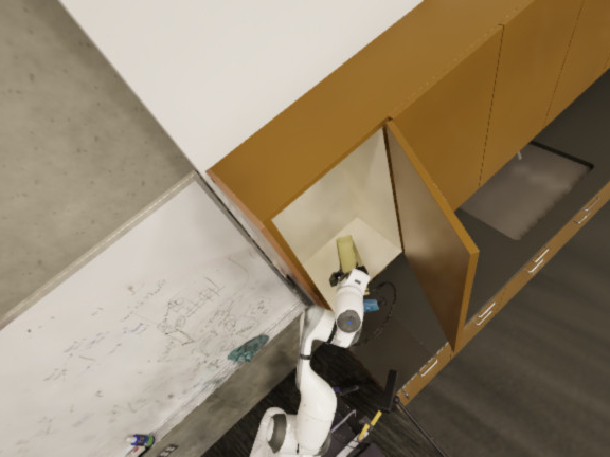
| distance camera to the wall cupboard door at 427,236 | 3.2 ft |
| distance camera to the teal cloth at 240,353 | 6.6 ft |
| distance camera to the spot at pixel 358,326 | 3.2 ft |
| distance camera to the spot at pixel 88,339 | 4.4 ft |
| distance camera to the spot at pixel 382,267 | 5.0 ft |
